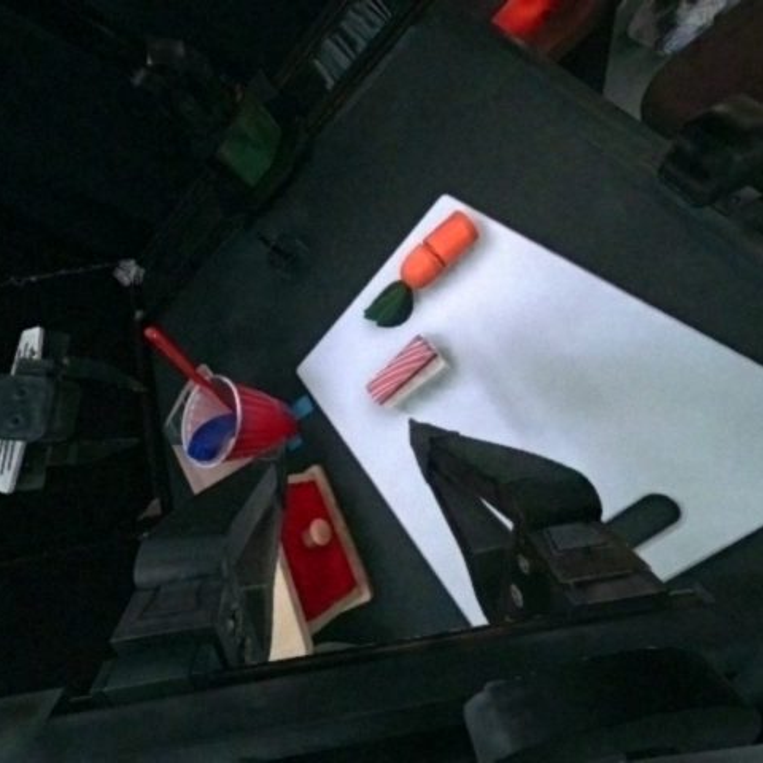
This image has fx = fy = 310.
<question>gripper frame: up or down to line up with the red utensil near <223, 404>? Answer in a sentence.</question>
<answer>For pointing at the red utensil near <223, 404>, the required vertical shift in the gripper's own frame is down.</answer>
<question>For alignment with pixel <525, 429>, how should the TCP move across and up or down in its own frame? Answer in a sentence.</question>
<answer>Aligning the claw with pixel <525, 429> in the tool frame takes 0.16 m right and 0.07 m down.</answer>
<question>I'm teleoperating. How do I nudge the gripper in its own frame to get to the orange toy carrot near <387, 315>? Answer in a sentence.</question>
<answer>It's 0.06 m right, 0.00 m up and 0.21 m forward.</answer>
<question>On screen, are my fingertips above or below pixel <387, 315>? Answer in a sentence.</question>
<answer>In the camera image, the fingertips are below pixel <387, 315>.</answer>
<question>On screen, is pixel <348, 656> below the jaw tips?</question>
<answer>Yes.</answer>
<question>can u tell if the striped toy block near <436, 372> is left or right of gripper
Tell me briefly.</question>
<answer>Hmm, right.</answer>
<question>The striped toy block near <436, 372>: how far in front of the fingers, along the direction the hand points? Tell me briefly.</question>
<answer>The striped toy block near <436, 372>: 0.13 m.</answer>
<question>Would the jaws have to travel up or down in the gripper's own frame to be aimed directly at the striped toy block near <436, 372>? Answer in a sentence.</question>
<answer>For pointing at the striped toy block near <436, 372>, the required vertical shift in the gripper frame is down.</answer>
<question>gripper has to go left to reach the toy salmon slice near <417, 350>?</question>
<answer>no</answer>
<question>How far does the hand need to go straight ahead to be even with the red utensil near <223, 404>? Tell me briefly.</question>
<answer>Still 0.19 m.</answer>
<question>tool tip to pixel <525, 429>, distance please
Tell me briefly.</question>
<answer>Approximately 0.19 m.</answer>
